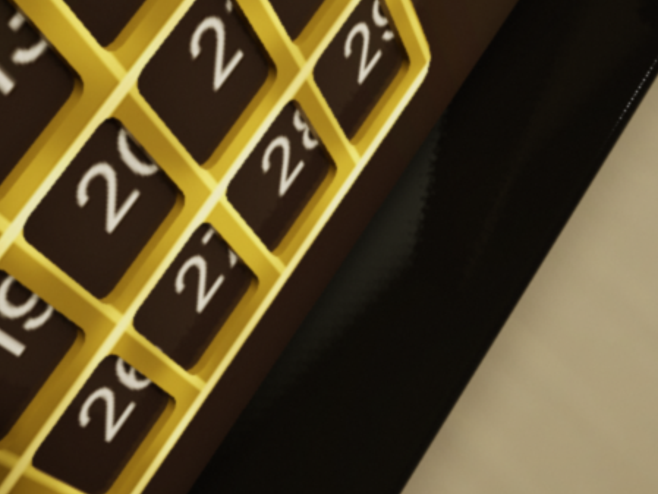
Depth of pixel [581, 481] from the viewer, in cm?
About 11.7 cm.
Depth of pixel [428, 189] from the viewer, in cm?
About 10.3 cm.
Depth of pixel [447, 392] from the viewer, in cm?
About 9.7 cm.
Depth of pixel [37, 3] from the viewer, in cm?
About 6.1 cm.
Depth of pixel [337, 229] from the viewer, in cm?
About 9.8 cm.
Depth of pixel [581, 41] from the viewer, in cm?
About 10.7 cm.
